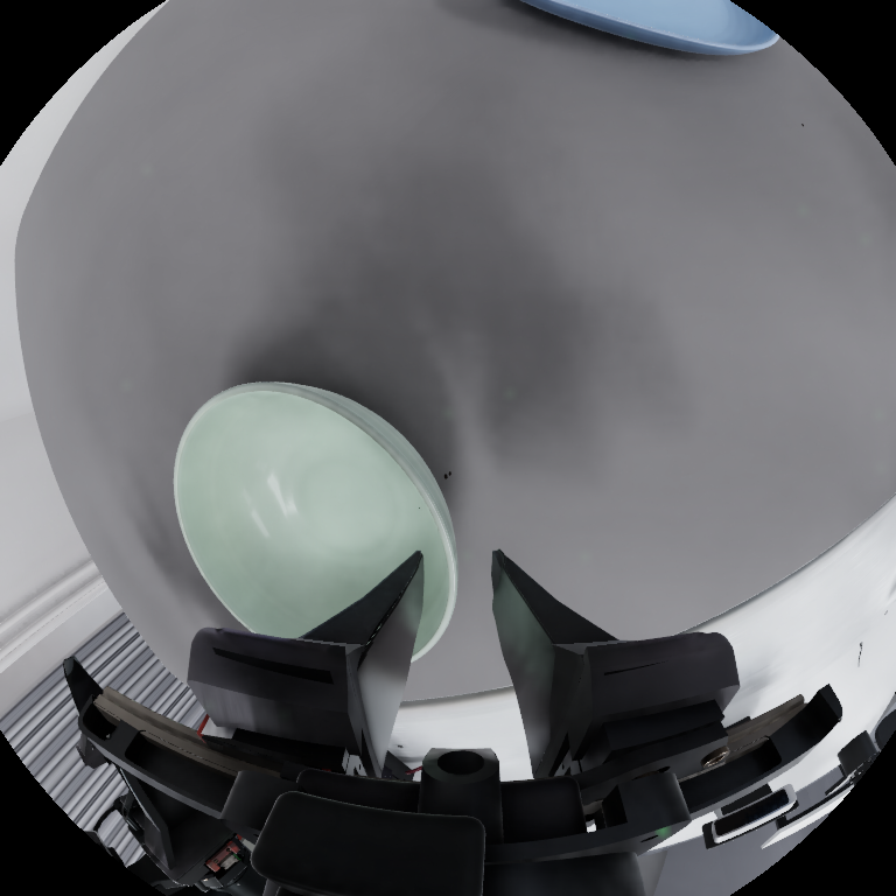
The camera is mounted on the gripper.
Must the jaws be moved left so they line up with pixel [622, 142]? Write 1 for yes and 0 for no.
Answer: 0
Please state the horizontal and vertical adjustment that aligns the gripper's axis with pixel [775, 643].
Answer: right: 9.1 in / down: 4.1 in
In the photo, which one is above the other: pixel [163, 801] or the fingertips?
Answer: the fingertips
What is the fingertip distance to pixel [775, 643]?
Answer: 10.0 in
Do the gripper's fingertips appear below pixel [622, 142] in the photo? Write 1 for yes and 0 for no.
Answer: 1
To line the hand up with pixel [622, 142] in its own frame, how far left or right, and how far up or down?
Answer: right: 2.9 in / up: 6.9 in
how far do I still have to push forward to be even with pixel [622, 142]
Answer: 1.4 in
